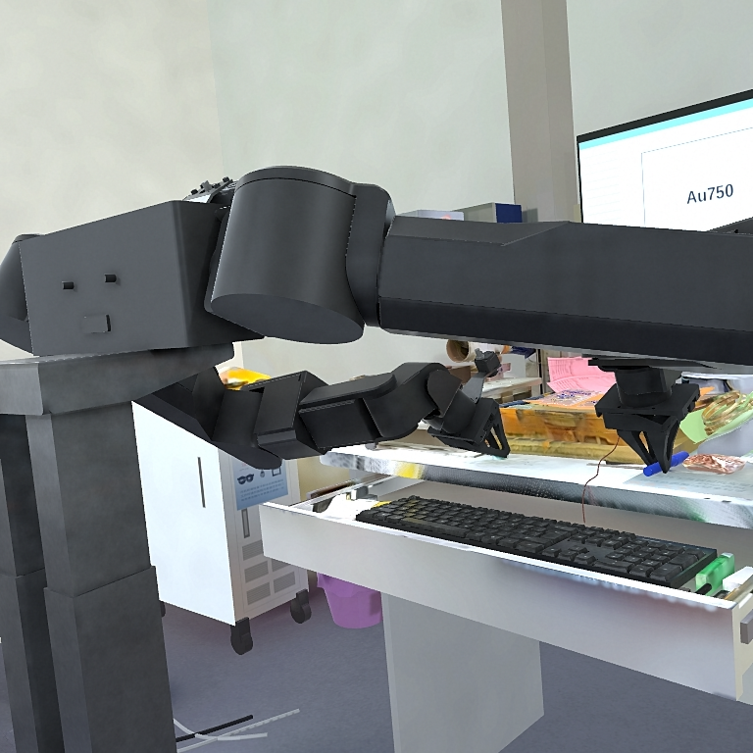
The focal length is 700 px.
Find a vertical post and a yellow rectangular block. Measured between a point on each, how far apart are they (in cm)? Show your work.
Vertical post: pixel (542, 90), depth ≈ 123.4 cm
Yellow rectangular block: pixel (548, 450), depth ≈ 99.8 cm
Difference in the image plane ≈ 60.8 cm
Depth difference = 123.4 − 99.8 = 23.6 cm
Total distance = √(difference in the image plane² + depth difference²) = √(60.8² + 23.6²) = 65.2 cm
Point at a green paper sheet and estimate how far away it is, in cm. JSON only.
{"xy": [693, 430], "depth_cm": 93.3}
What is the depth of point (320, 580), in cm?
220.8
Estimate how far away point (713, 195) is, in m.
1.085
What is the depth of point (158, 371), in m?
0.600
